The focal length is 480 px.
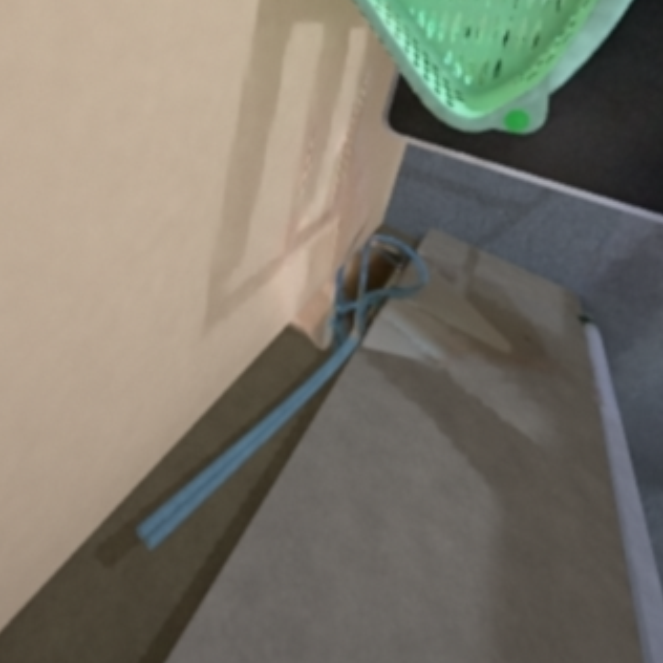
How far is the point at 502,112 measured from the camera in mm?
433

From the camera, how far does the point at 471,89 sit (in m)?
0.486

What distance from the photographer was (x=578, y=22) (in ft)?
1.301

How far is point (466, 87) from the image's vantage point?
0.486 metres

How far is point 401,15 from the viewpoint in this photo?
1.513 ft

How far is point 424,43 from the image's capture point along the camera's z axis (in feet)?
1.548

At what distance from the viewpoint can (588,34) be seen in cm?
38.8

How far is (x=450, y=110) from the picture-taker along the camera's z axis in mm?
447
